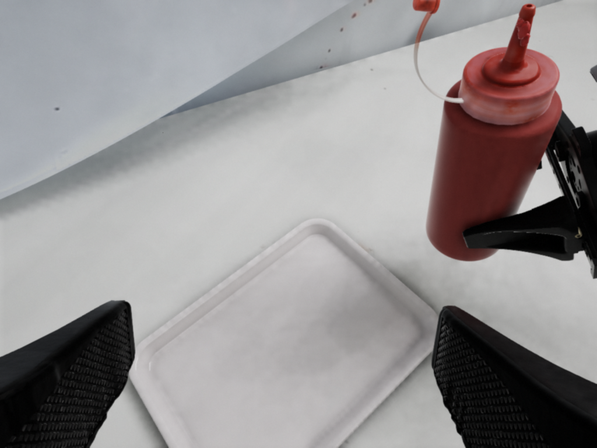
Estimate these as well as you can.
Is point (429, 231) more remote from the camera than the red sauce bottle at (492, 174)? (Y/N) Y
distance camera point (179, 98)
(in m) ~0.472 metres
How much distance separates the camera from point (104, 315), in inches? ~4.0 inches
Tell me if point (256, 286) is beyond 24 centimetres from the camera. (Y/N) Y
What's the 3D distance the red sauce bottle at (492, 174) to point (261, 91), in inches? ~17.6 inches
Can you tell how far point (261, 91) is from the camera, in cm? ~62.5 centimetres
